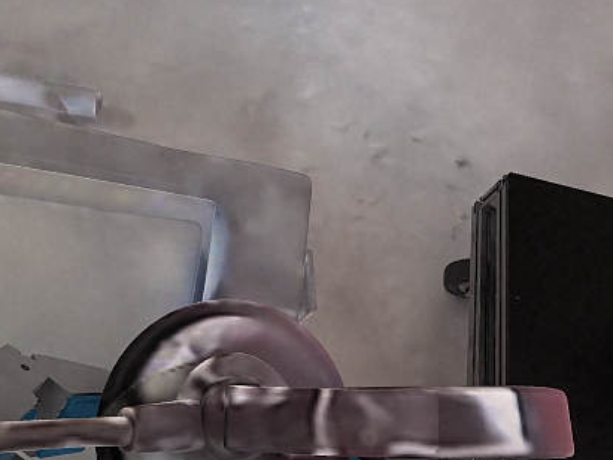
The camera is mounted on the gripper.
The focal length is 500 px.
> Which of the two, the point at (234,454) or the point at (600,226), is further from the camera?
The point at (600,226) is further.
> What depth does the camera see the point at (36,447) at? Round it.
Looks like 4 in.
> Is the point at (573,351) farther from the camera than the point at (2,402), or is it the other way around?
Looks like the point at (573,351).
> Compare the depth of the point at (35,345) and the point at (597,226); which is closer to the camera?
Pretty sure it's the point at (35,345).
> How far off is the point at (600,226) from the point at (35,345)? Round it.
40 in
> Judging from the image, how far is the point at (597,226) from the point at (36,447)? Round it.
Around 42 in, point to point.
